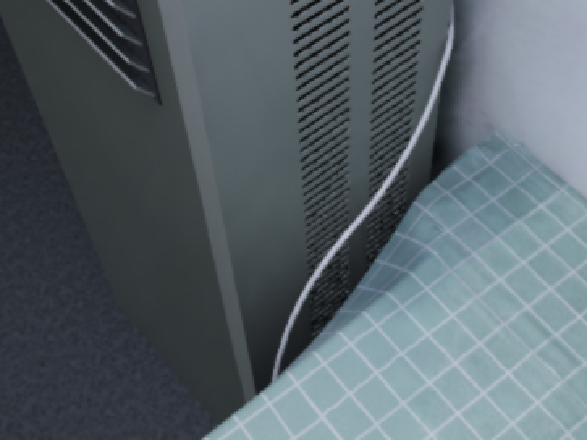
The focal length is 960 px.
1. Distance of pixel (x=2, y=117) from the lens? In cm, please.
232.2 cm.
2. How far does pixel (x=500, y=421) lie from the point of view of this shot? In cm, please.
105.8 cm.
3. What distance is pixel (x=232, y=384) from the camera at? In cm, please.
152.0 cm.
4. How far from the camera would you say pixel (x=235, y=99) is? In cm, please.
90.1 cm.
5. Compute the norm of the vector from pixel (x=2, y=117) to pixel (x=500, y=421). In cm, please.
163.5 cm.
